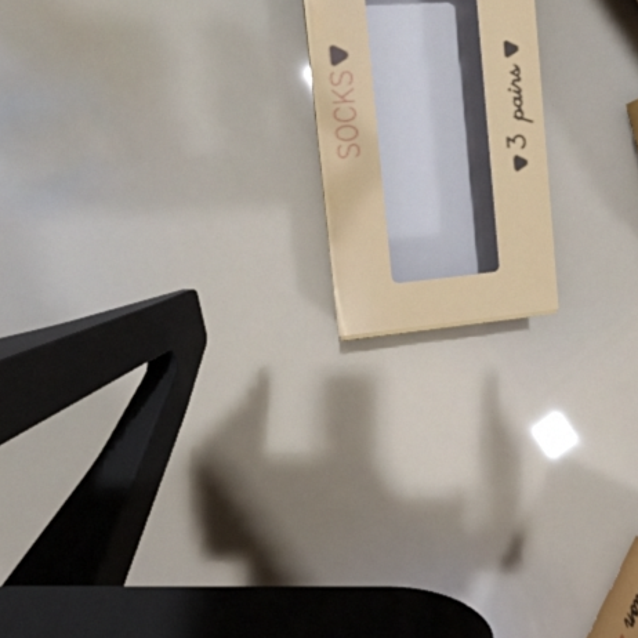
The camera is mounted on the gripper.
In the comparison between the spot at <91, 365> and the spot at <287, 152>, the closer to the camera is the spot at <91, 365>.
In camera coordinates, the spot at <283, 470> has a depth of 244 mm.
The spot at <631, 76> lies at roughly 204 mm from the camera.
